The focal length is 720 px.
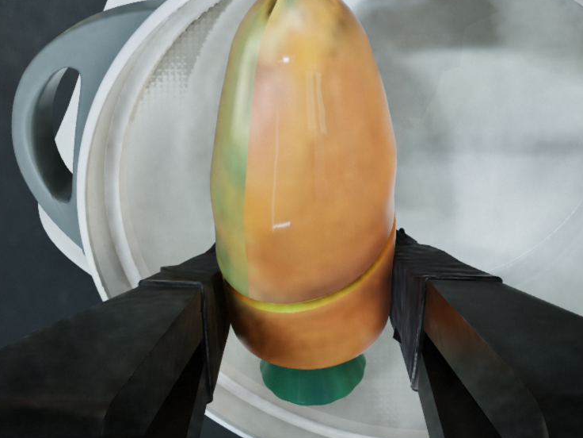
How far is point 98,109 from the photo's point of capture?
4.79 inches

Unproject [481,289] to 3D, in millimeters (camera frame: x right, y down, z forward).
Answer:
(30, 11, 113)

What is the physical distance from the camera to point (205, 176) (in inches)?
7.14

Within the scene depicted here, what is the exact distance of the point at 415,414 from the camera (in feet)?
0.550

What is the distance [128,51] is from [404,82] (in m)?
0.074

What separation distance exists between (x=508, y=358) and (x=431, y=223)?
101 mm

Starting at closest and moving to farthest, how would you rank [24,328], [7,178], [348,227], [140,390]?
[140,390] → [348,227] → [7,178] → [24,328]

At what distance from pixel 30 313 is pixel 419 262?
0.682 feet

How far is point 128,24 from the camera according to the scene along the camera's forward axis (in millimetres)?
123

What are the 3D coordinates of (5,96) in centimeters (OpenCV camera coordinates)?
(-9.4, -4.0, 23.6)

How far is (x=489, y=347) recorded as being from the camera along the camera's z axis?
9.0 cm

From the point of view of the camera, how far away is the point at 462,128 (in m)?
0.169

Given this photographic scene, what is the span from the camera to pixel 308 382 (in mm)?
145

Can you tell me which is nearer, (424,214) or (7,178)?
(424,214)

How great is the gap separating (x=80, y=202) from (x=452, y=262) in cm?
6.9

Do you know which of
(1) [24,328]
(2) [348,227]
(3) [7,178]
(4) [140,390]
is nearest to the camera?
(4) [140,390]

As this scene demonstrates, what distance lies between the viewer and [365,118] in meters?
0.113

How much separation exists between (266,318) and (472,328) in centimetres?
4.2

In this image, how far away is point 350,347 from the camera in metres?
0.133

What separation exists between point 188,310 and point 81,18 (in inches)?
5.35

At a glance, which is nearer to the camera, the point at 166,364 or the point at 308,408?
the point at 166,364

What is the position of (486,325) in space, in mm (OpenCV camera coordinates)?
(26, 14, 97)
